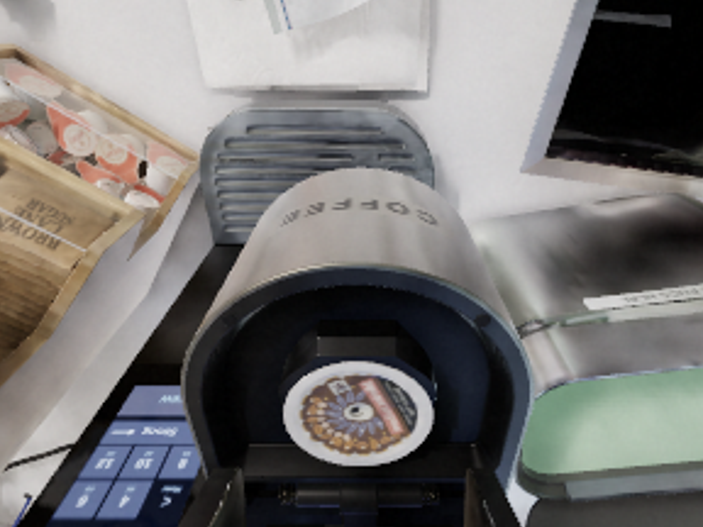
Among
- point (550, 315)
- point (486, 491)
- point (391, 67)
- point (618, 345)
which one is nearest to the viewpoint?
point (486, 491)

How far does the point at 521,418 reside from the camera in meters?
0.142

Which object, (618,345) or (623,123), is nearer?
(618,345)

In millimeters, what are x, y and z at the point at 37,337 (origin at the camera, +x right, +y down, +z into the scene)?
(-162, 40, 227)

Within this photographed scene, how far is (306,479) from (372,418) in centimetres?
4.3

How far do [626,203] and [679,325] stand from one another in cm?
17.7

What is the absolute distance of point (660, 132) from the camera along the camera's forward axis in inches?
25.12

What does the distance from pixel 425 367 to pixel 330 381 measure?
0.031 m

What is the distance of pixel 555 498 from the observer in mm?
283

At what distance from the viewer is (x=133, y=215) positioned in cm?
27.8

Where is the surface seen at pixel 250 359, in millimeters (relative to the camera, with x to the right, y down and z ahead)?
(-35, 34, 149)

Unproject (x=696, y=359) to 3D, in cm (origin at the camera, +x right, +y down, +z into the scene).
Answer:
(19.0, 5.4, 22.3)

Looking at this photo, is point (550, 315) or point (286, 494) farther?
point (550, 315)

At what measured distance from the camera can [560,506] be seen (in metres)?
0.285

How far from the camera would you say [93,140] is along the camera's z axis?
0.362m

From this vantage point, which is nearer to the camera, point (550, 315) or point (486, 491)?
point (486, 491)

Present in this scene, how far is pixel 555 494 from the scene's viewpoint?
28.4 cm

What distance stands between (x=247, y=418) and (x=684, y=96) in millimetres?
782

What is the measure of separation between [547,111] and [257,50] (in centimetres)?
24.8

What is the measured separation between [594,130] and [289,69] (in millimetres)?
481

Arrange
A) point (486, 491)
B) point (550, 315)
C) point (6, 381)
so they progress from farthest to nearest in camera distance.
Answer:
point (550, 315) → point (6, 381) → point (486, 491)

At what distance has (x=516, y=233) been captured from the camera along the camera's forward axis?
379 mm

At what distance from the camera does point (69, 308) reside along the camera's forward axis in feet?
0.772
